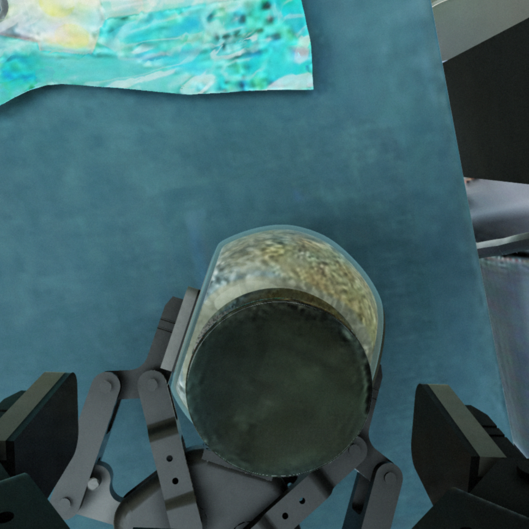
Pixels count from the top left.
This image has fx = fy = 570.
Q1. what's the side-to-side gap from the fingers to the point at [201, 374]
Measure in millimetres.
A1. Roughly 16 mm left.

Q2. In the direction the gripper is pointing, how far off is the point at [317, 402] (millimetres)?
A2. Approx. 44 mm.

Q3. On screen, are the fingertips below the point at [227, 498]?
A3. No.

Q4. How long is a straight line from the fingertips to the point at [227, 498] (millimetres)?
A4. The gap is 105 mm.

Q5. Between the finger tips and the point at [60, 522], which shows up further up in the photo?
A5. In the photo, the finger tips appear further up.

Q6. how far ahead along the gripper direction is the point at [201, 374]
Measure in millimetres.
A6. Something like 44 mm.

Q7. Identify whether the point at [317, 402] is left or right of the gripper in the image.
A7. Looks like right.

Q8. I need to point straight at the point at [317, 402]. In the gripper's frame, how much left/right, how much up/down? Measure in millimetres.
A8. The gripper should go 24 mm right and 20 mm down.

